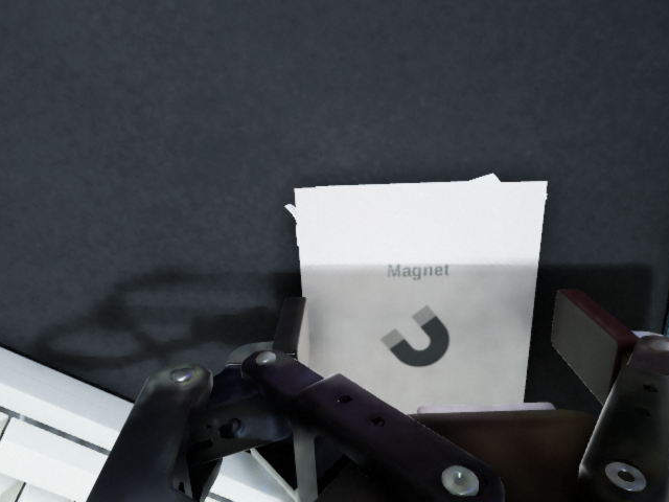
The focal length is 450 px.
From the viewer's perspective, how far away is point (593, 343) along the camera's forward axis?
0.131 metres

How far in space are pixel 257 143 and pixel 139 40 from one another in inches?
1.92

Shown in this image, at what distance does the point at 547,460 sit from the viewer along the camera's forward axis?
0.080 meters

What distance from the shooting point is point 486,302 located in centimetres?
15.9

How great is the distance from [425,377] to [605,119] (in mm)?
111

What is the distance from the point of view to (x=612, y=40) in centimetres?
14.4

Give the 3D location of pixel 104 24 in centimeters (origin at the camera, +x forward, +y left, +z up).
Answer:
(14.7, 7.4, 7.2)

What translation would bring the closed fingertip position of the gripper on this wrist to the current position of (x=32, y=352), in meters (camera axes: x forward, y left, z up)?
(0.015, 0.155, -0.021)

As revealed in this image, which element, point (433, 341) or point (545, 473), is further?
point (433, 341)

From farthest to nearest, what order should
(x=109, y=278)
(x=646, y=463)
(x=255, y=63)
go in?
(x=109, y=278)
(x=255, y=63)
(x=646, y=463)

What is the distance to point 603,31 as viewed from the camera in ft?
0.469

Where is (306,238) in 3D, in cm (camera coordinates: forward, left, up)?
(15.3, 0.9, 0.4)

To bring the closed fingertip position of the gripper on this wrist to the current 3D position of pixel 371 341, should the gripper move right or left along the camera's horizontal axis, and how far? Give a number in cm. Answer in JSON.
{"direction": "left", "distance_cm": 2.0}

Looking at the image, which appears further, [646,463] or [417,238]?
[417,238]

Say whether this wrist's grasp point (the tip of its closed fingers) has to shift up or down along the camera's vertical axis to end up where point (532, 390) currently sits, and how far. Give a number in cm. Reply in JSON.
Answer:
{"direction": "down", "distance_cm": 3.9}

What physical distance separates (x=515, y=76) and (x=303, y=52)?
0.071 meters

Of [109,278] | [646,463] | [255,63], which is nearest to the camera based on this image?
[646,463]

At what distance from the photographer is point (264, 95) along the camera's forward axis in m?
0.152

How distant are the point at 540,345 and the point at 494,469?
11.4 cm

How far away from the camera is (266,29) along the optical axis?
0.479ft

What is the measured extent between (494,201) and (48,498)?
0.191 m

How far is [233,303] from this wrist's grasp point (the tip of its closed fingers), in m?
0.073

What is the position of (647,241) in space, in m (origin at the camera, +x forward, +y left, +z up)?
(0.164, -0.117, 0.004)

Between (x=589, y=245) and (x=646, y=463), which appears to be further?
(x=589, y=245)

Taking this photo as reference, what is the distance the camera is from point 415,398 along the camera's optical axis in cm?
17.2

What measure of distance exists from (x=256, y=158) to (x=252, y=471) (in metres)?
0.126

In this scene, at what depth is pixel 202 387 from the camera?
0.334ft
